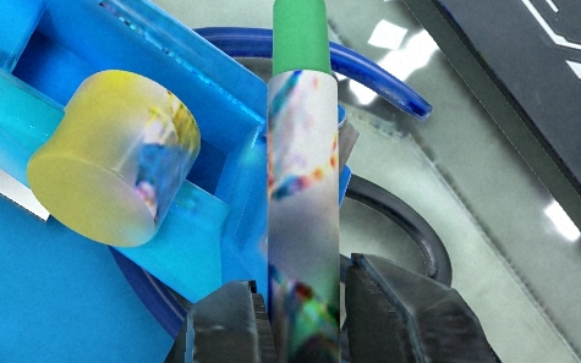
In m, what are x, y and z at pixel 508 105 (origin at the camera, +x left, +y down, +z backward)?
(-0.055, -0.019, -0.208)

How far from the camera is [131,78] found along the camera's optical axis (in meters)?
0.140

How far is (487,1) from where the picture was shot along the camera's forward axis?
0.207 metres

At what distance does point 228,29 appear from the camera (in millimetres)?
196

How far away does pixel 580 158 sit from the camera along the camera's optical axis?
0.664 ft

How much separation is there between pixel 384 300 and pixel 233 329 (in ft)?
0.057

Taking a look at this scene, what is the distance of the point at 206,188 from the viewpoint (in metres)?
0.173

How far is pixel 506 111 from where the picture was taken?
21.0 cm

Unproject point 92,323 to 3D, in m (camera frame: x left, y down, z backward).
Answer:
(0.047, 0.033, -0.181)

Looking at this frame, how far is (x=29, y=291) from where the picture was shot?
179 millimetres

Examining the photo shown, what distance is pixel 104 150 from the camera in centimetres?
13.0

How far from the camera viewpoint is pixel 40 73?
0.561ft

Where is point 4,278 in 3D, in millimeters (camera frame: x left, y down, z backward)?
(67, 22, -179)
